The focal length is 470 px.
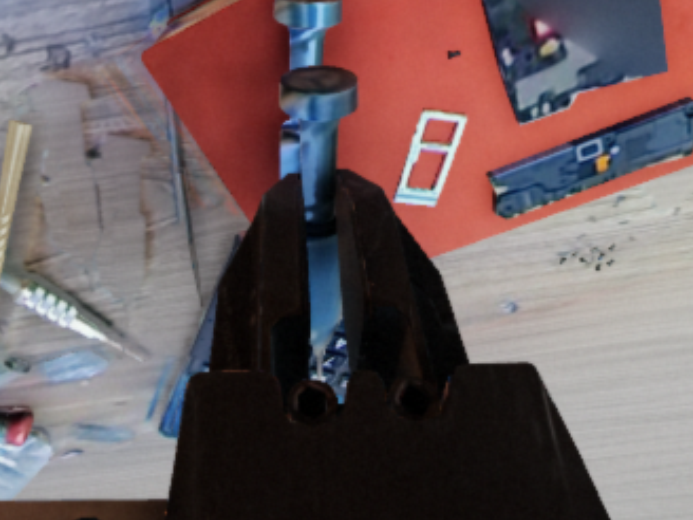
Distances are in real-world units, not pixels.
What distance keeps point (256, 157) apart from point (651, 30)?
122 mm

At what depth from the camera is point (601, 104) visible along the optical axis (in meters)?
0.151

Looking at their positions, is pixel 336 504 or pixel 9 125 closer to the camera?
pixel 336 504

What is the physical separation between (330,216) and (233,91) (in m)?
0.051

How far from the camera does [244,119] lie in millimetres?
140

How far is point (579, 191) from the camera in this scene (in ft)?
0.555

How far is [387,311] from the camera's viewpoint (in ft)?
0.252

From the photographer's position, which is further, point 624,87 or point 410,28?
point 624,87

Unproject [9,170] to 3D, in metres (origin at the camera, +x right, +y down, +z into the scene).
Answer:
(-0.138, -0.038, 0.175)

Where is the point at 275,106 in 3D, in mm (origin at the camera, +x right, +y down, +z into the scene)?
(-22, -49, 138)

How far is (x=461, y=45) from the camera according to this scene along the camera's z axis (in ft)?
0.432

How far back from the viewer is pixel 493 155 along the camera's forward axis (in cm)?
16.0

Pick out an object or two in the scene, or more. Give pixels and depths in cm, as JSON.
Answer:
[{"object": "red rectangular block", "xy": [413, 7], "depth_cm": 12.2}, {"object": "dark phone module", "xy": [666, 142], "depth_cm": 15.9}, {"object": "dark phone cover", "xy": [598, 13], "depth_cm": 12.8}, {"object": "silver screwdriver", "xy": [24, 294], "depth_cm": 21.6}, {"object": "blue screwdriver", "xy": [305, 20], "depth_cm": 10.5}, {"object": "silver sim tray", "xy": [423, 197], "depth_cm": 16.7}]

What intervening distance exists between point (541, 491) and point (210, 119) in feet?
0.418

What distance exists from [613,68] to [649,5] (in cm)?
1.8

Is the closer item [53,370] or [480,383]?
[480,383]

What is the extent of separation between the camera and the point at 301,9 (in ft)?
0.340

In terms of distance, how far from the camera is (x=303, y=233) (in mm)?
88
